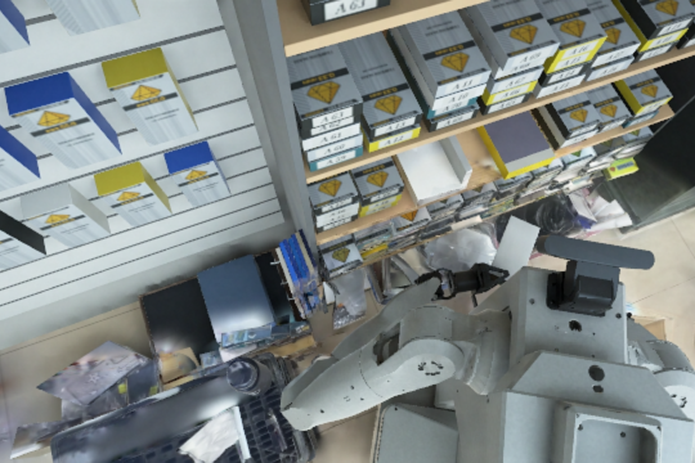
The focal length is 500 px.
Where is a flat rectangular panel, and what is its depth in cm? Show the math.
Pixel: (525, 238)
Endpoints: (499, 244), (530, 256)
Apparent size = sqrt((530 - 499)^2 + (256 - 244)^2) = 33 px
True size: about 9.0 cm
Distance from the camera = focal length * true size / apparent size = 500 * 9.0 / 33 = 136.4 cm
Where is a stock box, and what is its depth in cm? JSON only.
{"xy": [672, 44], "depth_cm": 96.8}
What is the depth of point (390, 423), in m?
1.433
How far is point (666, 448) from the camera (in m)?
0.687
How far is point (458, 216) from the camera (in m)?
1.382
